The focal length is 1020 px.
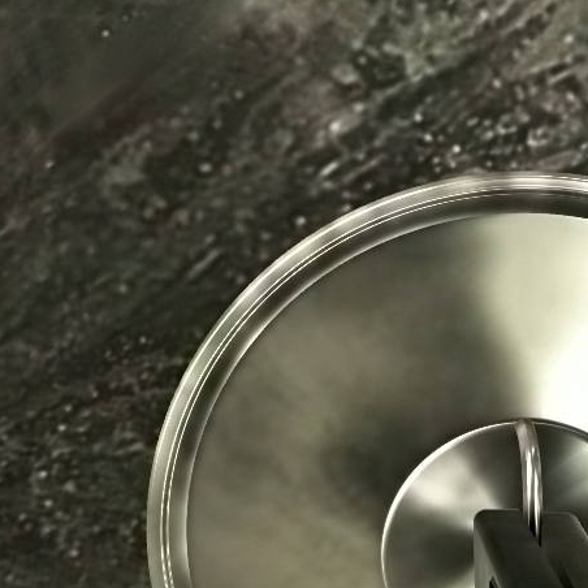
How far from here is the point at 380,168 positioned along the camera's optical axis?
0.292m

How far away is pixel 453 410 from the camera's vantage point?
163 mm

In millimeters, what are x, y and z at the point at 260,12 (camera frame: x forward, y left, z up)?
(290, 10, 81)

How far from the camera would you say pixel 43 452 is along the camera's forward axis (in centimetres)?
31.6

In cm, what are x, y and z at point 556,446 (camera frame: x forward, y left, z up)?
(16.4, -4.2, -2.4)

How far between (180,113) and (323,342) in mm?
150

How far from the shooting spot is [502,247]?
0.531 feet

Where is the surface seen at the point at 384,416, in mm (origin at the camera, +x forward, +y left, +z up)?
(164, -14, -20)

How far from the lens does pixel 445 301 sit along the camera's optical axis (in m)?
0.162

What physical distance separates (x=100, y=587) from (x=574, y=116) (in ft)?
0.658

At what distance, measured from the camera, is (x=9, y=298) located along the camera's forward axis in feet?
1.017

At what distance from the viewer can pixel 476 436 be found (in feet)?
0.535

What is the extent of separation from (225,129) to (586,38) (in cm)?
10.4

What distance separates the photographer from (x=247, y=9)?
0.290 metres

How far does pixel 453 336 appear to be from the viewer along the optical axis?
0.162 metres
